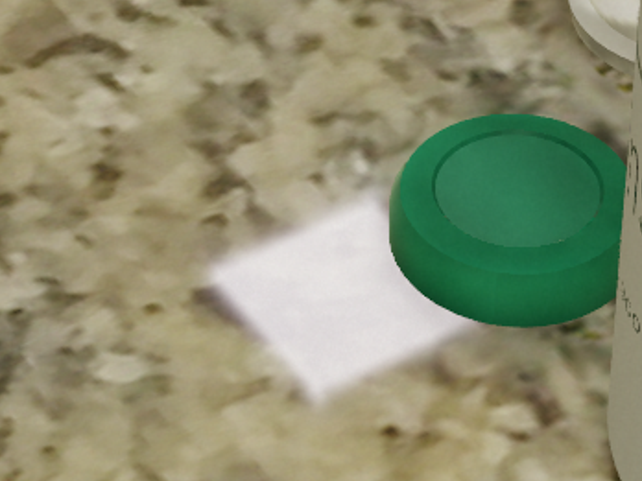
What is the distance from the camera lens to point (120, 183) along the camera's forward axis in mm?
523

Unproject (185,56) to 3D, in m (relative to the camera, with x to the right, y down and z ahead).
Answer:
(-0.018, -0.025, 0.541)

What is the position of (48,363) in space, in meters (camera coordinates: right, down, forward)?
(-0.034, 0.015, 0.500)

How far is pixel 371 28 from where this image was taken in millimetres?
545

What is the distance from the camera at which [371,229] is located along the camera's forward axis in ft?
1.70

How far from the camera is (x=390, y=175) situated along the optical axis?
52.4cm

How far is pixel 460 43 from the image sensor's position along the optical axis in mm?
543

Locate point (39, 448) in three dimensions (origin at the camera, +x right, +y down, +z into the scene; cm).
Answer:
(-3.4, 2.5, 48.9)

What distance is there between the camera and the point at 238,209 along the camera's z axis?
1.705 feet

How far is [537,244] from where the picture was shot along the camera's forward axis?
50.3 cm

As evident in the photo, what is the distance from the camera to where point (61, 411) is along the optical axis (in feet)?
1.62

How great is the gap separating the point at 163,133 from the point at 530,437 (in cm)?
7.2

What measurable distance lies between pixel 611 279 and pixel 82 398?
6.8 cm

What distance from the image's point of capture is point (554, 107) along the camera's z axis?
1.751 ft
